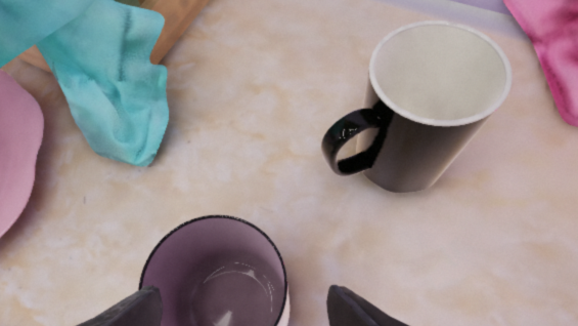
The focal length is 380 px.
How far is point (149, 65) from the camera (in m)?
0.335
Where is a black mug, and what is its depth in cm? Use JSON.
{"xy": [426, 108], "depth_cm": 32.4}
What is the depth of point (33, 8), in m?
0.274
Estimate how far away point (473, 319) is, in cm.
28.0
